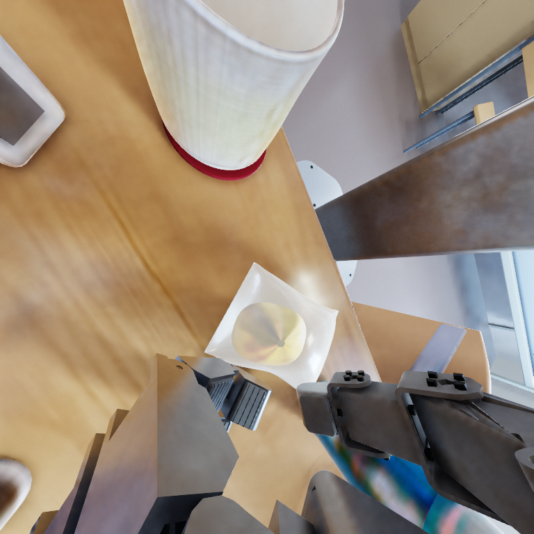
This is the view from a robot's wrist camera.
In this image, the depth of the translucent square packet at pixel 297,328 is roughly 11.1 centimetres.
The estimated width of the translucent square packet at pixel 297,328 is 8.2 centimetres.
